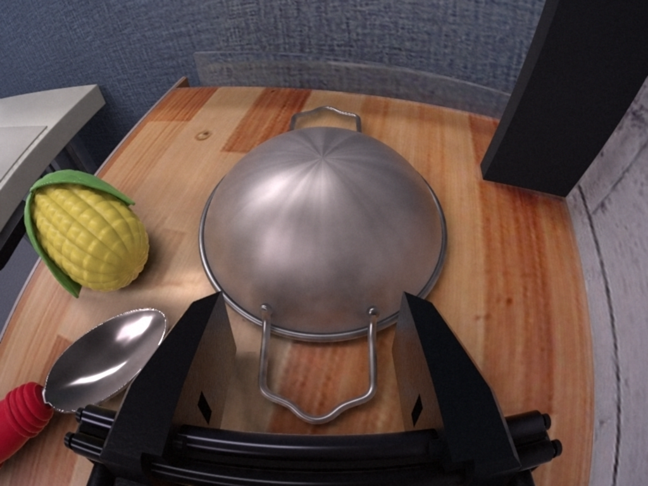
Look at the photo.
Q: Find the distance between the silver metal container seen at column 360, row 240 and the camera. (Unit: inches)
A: I'd estimate 3.8 inches.
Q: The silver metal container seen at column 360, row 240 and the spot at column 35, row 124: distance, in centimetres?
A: Roughly 31.1 centimetres.
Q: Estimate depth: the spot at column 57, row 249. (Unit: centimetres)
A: It's about 8.9 centimetres away.
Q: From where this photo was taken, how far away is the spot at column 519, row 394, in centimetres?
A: The spot at column 519, row 394 sits about 9.3 centimetres away.
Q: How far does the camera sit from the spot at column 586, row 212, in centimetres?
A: 12.2 centimetres.
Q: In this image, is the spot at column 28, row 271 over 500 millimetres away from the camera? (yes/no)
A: Yes.
